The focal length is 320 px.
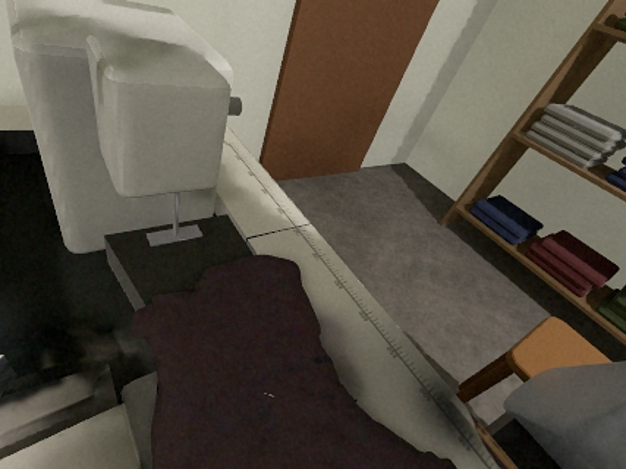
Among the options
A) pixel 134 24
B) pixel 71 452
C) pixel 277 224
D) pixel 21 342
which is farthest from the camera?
pixel 277 224

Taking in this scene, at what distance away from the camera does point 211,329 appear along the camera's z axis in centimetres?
30.8

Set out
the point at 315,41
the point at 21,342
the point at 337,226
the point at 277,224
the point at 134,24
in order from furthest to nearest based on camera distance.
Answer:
the point at 337,226
the point at 315,41
the point at 277,224
the point at 134,24
the point at 21,342

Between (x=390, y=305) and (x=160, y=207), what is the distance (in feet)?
4.183

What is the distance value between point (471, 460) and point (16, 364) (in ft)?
1.415

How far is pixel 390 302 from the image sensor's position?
1.507 meters

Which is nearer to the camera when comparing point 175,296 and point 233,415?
point 233,415

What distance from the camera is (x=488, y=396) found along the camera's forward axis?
4.280 ft

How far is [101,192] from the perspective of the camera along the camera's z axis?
1.113ft

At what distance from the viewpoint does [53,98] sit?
25.9 cm

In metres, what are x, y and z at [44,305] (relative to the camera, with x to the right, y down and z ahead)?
(-0.291, 0.077, 0.327)

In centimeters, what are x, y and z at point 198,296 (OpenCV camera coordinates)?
(-12.2, 6.6, 33.2)

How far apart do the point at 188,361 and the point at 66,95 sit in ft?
0.838

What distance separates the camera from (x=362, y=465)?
26.4 centimetres

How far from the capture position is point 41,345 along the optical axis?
0.300 meters

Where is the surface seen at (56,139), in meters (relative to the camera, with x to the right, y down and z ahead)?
(-0.238, -0.087, 0.280)

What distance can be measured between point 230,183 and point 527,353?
2.787ft

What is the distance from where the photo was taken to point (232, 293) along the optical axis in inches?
13.61

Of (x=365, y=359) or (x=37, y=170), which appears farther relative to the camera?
(x=37, y=170)

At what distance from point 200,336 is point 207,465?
0.104 metres

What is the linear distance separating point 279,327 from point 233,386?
7.6 centimetres

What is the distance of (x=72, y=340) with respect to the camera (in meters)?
0.312
